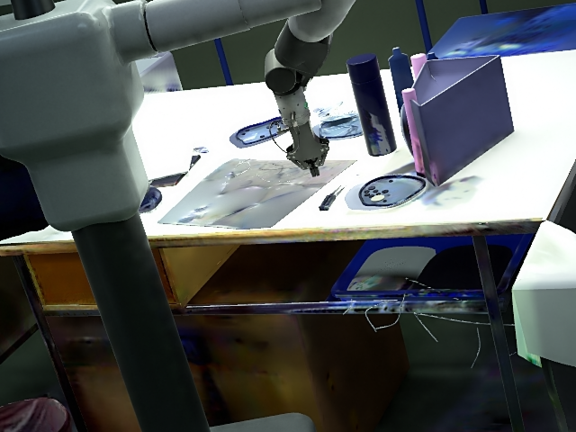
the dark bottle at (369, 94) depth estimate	2.54 m
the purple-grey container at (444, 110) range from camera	2.35 m
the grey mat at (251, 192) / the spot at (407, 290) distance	0.42 m
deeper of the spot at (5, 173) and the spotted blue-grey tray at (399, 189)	the spot at (5, 173)
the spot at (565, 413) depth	1.94 m
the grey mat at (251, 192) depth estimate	2.59 m
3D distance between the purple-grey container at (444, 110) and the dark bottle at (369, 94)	0.23 m
